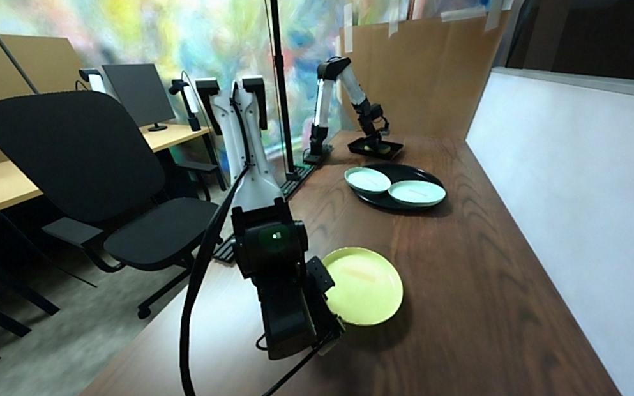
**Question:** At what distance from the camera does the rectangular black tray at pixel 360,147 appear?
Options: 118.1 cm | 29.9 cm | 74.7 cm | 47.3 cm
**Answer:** 118.1 cm

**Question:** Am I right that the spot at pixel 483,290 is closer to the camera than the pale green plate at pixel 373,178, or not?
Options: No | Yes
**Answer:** Yes

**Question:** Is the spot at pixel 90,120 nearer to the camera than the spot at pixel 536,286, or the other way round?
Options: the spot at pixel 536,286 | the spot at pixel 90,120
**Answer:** the spot at pixel 536,286

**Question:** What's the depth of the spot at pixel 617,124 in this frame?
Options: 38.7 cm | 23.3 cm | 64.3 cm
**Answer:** 38.7 cm

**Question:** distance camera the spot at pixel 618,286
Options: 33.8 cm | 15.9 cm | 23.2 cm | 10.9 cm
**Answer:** 33.8 cm

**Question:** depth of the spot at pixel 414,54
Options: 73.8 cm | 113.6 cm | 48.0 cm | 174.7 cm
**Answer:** 113.6 cm

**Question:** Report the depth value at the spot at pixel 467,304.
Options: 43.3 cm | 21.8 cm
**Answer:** 43.3 cm

